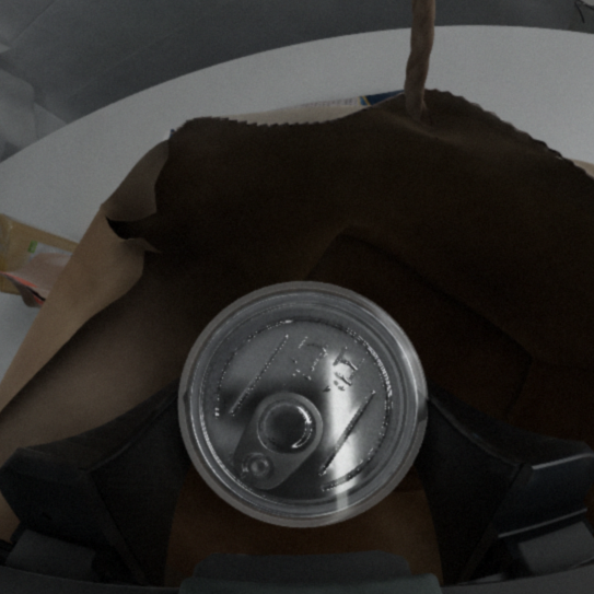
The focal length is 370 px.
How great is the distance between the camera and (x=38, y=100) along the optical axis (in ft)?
2.494

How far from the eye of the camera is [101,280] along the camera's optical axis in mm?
121

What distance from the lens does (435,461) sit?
0.091m

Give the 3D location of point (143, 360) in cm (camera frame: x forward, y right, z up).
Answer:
(17.8, -8.0, -3.3)

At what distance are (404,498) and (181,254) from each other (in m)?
0.212

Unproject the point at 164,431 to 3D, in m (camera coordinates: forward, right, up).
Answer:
(0.092, -0.036, -0.037)

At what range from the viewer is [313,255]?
29.1cm

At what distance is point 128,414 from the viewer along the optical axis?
0.290 feet

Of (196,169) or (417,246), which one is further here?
(417,246)

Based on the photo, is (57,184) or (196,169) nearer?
(196,169)

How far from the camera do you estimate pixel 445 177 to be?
0.134 metres

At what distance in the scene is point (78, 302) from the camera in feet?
0.390

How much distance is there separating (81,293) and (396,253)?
24.6cm

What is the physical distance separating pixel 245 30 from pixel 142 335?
2.609ft

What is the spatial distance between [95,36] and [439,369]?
95.7 cm

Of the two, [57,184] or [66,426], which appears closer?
[66,426]

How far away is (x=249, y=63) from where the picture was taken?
0.401 m

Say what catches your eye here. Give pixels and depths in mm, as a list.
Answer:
- can (287,396): 100 mm
